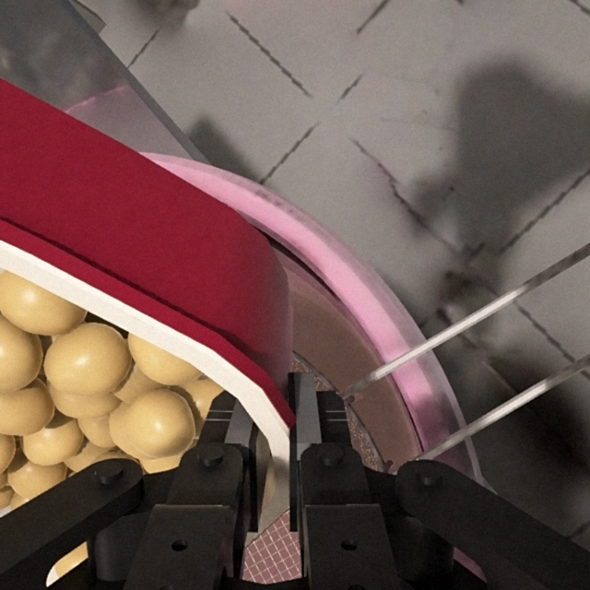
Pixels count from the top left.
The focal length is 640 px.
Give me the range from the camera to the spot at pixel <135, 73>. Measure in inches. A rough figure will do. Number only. 54
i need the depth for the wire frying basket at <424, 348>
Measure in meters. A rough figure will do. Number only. 0.24
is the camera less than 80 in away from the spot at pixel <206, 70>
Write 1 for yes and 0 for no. 1
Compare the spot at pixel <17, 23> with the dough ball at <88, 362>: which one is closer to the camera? dough ball at <88, 362>
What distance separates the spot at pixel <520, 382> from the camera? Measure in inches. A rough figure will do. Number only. 43
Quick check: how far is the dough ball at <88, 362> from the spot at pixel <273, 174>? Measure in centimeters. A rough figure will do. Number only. 110
